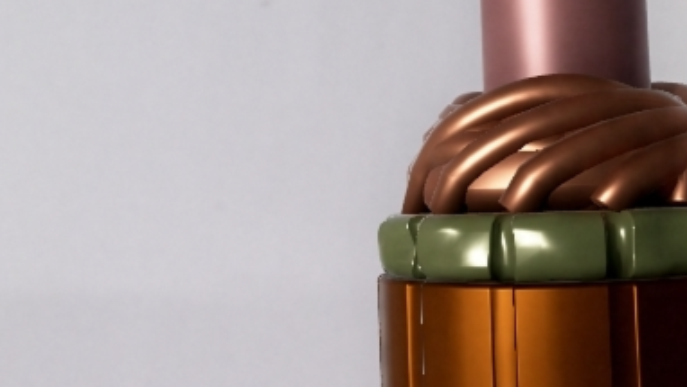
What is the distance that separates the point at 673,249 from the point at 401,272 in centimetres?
2.1

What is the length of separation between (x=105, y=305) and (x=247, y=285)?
19 millimetres

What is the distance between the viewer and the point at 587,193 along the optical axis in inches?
3.36

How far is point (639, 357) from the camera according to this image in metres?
0.082

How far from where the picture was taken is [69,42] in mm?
162

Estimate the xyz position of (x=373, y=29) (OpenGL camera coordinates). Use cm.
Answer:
(0.4, 2.1, -15.7)

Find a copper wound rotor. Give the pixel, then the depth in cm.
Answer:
[506,353], 8.4 cm

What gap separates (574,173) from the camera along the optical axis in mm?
85

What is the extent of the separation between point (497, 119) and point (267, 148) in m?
0.072

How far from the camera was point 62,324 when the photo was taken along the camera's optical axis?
0.162 m

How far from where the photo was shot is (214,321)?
160 mm

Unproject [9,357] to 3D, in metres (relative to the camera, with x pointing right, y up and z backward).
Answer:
(-0.044, -0.022, -0.163)

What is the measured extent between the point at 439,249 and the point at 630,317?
14 millimetres

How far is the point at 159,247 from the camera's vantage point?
0.161m

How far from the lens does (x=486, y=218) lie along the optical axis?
0.086 meters
